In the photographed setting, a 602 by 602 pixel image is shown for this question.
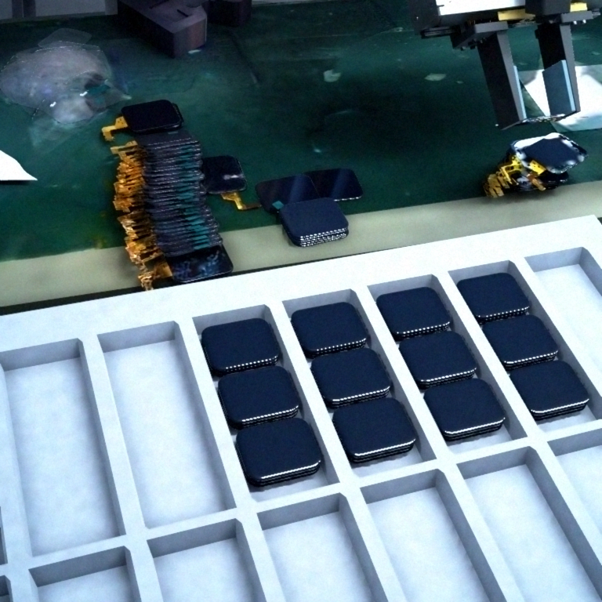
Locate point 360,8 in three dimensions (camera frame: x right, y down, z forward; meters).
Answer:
(0.060, -0.291, 0.928)

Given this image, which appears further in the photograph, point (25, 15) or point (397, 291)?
point (25, 15)

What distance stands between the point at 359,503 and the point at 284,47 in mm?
487

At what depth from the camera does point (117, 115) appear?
2.547ft

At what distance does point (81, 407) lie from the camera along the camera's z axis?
0.579m

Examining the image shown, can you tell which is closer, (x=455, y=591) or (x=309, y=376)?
(x=455, y=591)

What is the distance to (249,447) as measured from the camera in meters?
0.559

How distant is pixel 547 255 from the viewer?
69.5 cm

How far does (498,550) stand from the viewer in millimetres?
524

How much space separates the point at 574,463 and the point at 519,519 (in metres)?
0.059

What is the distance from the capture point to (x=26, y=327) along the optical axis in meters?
0.598

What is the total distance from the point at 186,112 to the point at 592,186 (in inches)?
13.54

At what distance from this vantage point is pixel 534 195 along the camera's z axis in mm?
758

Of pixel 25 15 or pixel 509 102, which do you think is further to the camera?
pixel 25 15

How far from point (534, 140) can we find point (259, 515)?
404 millimetres

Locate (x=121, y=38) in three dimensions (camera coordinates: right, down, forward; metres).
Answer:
(-0.164, -0.240, 0.853)

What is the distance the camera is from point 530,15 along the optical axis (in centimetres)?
67.1
